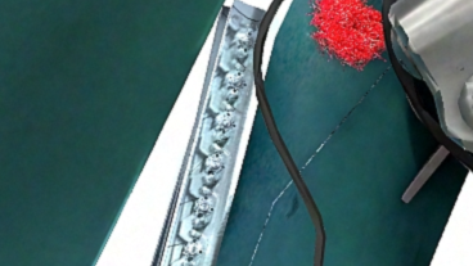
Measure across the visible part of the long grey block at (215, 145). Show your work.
Physical size ≈ 3.5 cm
Opposite edges: (194, 140), (243, 153)
Size in pixels = √((243 - 194)² + (153 - 140)²) = 51 px
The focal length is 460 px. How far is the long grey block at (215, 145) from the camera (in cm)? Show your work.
Distance from the camera = focal length × physical size / size in pixels = 460 × 3.5 / 51 = 31.6 cm
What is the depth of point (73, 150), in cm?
35.3
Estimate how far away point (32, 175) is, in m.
0.347
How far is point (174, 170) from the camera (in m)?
0.363
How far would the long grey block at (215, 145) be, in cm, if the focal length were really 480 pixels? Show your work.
Distance from the camera = focal length × physical size / size in pixels = 480 × 3.5 / 51 = 32.9 cm
